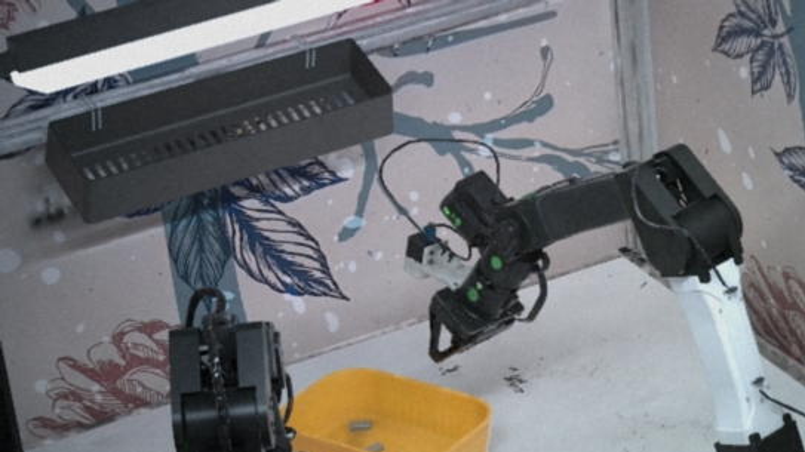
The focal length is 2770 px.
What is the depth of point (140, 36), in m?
2.090
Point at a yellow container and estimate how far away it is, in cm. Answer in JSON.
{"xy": [449, 448], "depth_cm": 318.1}
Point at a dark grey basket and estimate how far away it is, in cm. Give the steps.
Pixel: (131, 185)
Endpoints: (49, 170), (379, 71)
Size in the image = sqrt((379 - 49)^2 + (170 - 71)^2) = 345 px
True size: about 42.0 cm
Depth = focal length * true size / size in the image = 2770 * 42.0 / 345 = 337.2 cm
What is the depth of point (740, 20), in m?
3.331
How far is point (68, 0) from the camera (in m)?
3.238
